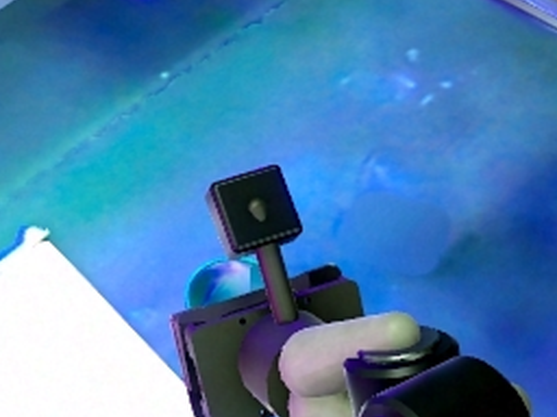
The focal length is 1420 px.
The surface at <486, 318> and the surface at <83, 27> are 43.4 centimeters apart.
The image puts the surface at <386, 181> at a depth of 111.6 centimeters.
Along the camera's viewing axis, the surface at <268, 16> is 123.6 centimeters out.
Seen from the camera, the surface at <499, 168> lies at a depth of 113.1 centimeters.
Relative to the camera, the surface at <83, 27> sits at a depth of 121.7 centimeters.
